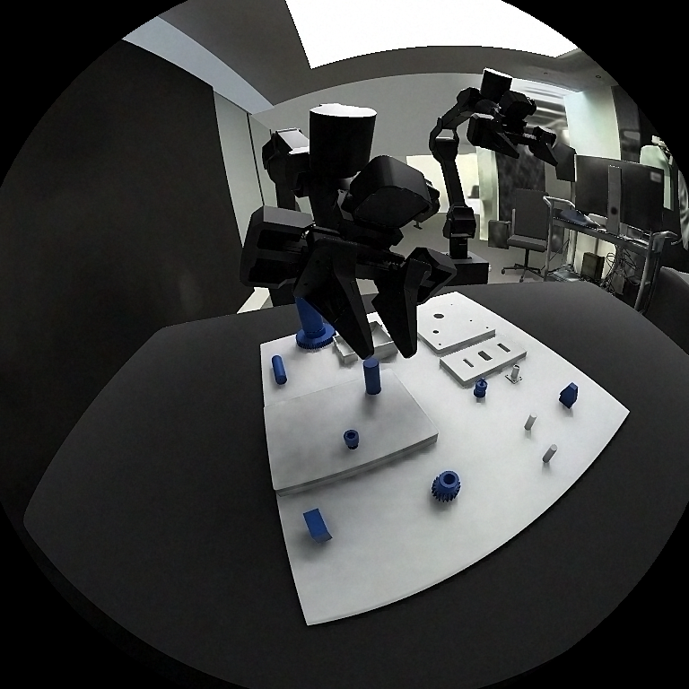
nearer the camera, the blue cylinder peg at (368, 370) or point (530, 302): blue cylinder peg at (368, 370)
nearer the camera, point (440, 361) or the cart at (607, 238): point (440, 361)
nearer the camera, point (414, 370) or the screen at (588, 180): point (414, 370)
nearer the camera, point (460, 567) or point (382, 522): point (460, 567)
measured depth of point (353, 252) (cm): 16.6
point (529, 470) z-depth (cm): 16.7
